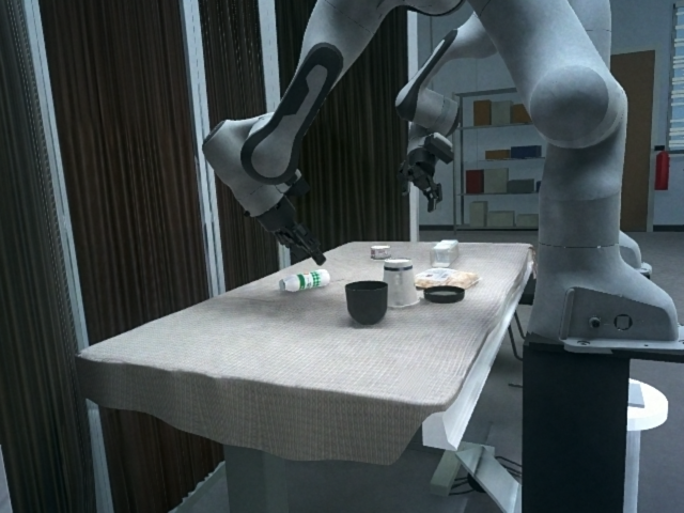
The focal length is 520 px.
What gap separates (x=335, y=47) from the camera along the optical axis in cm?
85.0

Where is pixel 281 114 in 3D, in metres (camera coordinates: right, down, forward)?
(-0.101, -0.236, 0.868)

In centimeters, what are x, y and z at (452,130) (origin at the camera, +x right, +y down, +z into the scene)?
(30.9, -35.0, 145.5)

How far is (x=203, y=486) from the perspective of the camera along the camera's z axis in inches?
56.00

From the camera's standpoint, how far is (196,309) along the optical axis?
3.503 ft

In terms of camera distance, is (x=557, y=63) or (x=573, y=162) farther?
(x=573, y=162)

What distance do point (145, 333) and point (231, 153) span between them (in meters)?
0.36

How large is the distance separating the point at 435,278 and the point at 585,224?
44.3cm

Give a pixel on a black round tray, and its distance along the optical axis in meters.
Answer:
(459, 292), 1.058 meters

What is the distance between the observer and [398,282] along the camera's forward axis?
1000mm

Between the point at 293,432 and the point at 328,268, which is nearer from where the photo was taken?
the point at 293,432

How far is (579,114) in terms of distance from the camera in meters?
0.64

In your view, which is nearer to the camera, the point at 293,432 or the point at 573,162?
the point at 293,432

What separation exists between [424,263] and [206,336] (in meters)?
0.71

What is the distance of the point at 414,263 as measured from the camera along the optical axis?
143.1 cm

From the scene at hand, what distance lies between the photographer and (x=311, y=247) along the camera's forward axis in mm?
1044

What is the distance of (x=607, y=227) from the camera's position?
28.57 inches

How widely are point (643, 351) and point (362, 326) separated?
1.372 ft

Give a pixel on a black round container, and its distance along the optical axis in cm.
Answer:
(373,311), 88.2 cm
